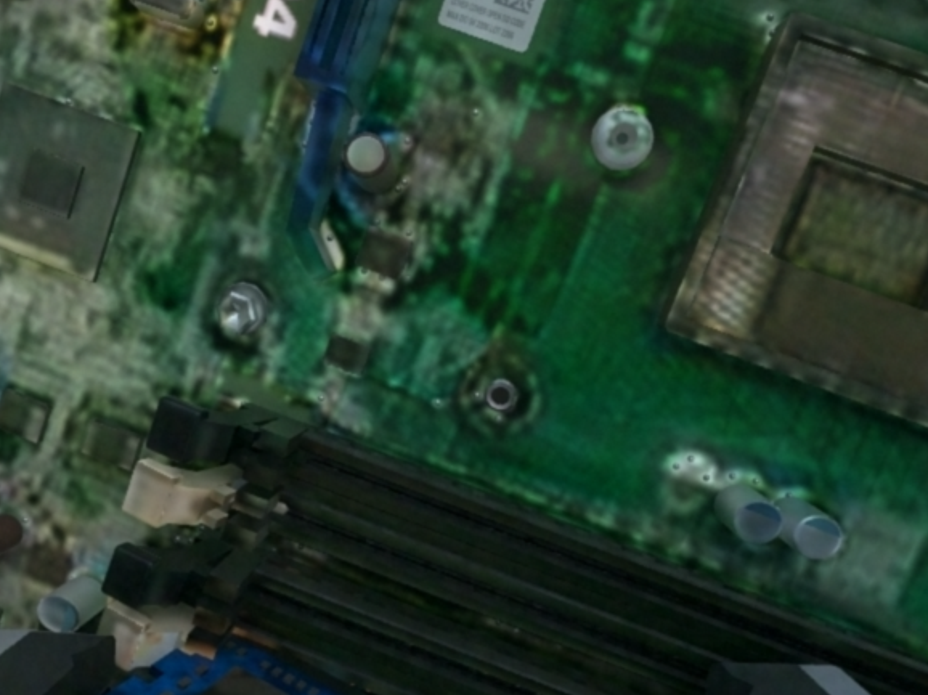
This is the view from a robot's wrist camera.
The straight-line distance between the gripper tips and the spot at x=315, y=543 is 0.9 in.
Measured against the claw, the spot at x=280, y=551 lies left.
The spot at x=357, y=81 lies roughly 3.2 in from the fingertips.
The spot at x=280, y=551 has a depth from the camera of 4.0 in.
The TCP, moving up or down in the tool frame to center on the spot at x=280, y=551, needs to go 0.6 in up.
